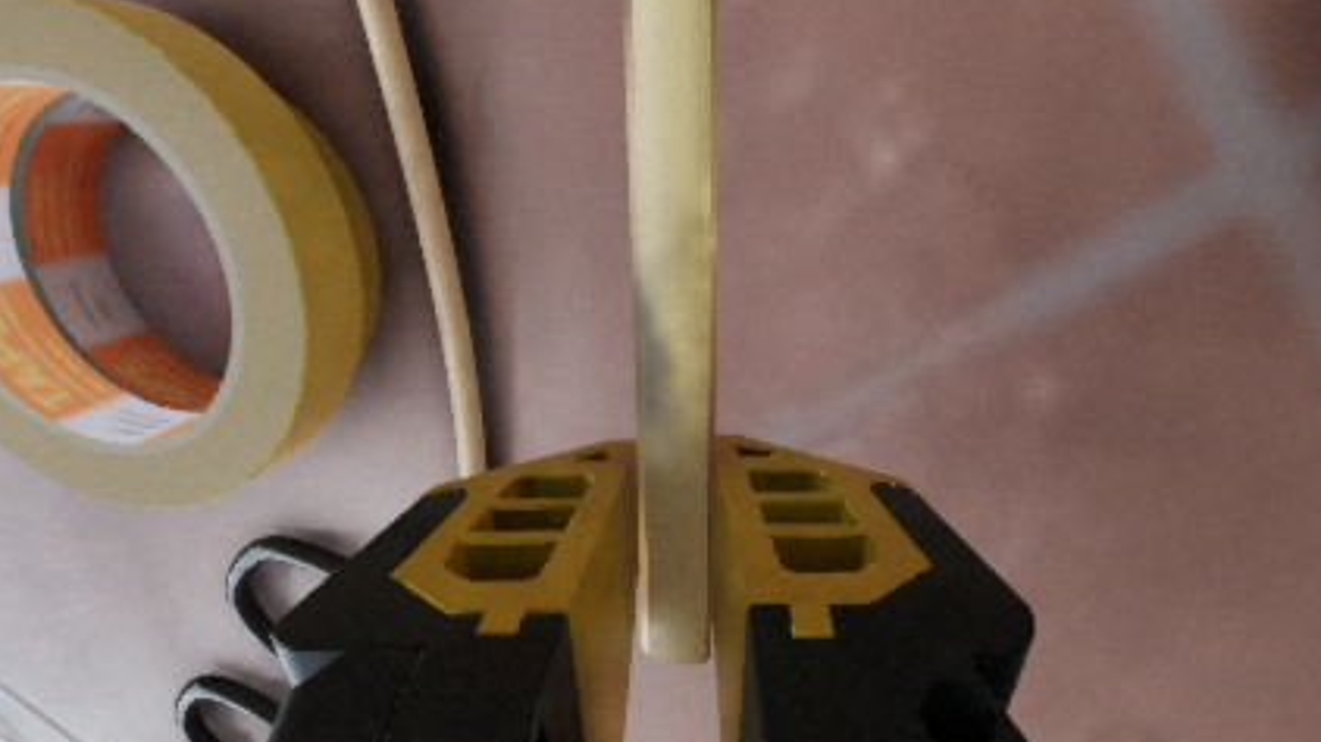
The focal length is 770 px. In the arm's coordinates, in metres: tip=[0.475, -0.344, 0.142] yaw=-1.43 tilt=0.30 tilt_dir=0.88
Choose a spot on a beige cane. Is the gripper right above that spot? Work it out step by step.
Beige cane: at (458, 333)
Spot straight below the gripper: (725, 377)
Error right in the picture ≈ -0.059 m
Error up in the picture ≈ 0.010 m
Picture right, in the arm's axes = (cos(yaw), sin(yaw)) = (cos(-1.43), sin(-1.43)) = (0.140, -0.990)
Picture up, in the arm's axes = (-sin(yaw), cos(yaw)) = (0.990, 0.140)
Move = error right × picture right + error up × picture up = -0.059 × (0.140, -0.990) + 0.010 × (0.990, 0.140) = (0.002, 0.060) m
Target = tip + move = (0.475, -0.344) + (0.002, 0.060) = (0.477, -0.284) m
Distance to move = √(0.002² + 0.060²) = 0.060 m
Lined up (within 0.02 m)? 0.060 ≥ 0.02, so no
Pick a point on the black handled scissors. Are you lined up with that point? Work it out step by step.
Black handled scissors: at (258, 630)
Spot straight below the gripper: (725, 377)
Error right in the picture ≈ -0.136 m
Error up in the picture ≈ -0.086 m
Picture right, in the arm's axes = (cos(yaw), sin(yaw)) = (cos(-1.43), sin(-1.43)) = (0.140, -0.990)
Picture up, in the arm's axes = (-sin(yaw), cos(yaw)) = (0.990, 0.140)
Move = error right × picture right + error up × picture up = -0.136 × (0.140, -0.990) + (-0.086) × (0.990, 0.140) = (-0.104, 0.123) m
Target = tip + move = (0.475, -0.344) + (-0.104, 0.123) = (0.371, -0.221) m
Distance to move = √((-0.104)² + 0.123²) = 0.161 m
Lined up (within 0.02 m)? 0.161 ≥ 0.02, so no
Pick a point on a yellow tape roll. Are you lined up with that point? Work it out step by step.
Yellow tape roll: at (242, 154)
Spot straight below the gripper: (725, 377)
Error right in the picture ≈ -0.084 m
Error up in the picture ≈ 0.051 m
Picture right, in the arm's axes = (cos(yaw), sin(yaw)) = (cos(-1.43), sin(-1.43)) = (0.140, -0.990)
Picture up, in the arm's axes = (-sin(yaw), cos(yaw)) = (0.990, 0.140)
Move = error right × picture right + error up × picture up = -0.084 × (0.140, -0.990) + 0.051 × (0.990, 0.140) = (0.039, 0.090) m
Target = tip + move = (0.475, -0.344) + (0.039, 0.090) = (0.514, -0.254) m
Distance to move = √(0.039² + 0.090²) = 0.098 m
Lined up (within 0.02 m)? 0.098 ≥ 0.02, so no
